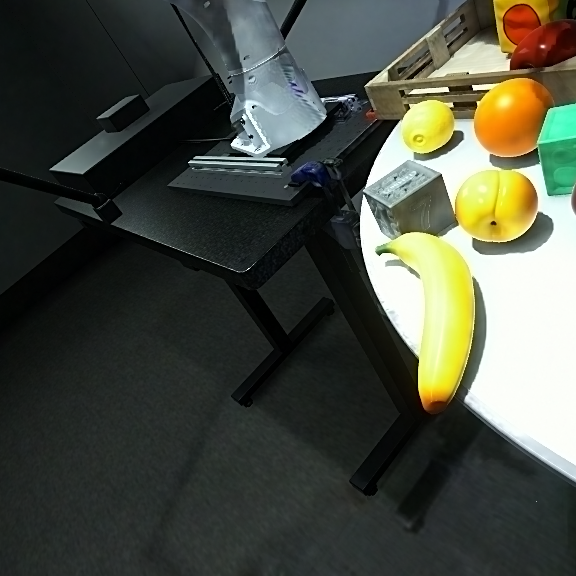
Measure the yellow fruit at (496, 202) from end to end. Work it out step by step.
True size ≈ 5.7 cm
Endpoints: (496, 170), (496, 241)
Apparent size = 241 - 170 = 71 px
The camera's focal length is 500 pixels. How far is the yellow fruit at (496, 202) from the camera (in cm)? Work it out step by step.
Depth = focal length * true size / apparent size = 500 * 5.7 / 71 = 40.1 cm
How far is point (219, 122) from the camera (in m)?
1.381
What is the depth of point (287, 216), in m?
0.788
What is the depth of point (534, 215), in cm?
38.8
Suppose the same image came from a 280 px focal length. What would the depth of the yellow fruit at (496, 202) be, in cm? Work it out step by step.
Depth = focal length * true size / apparent size = 280 * 5.7 / 71 = 22.5 cm
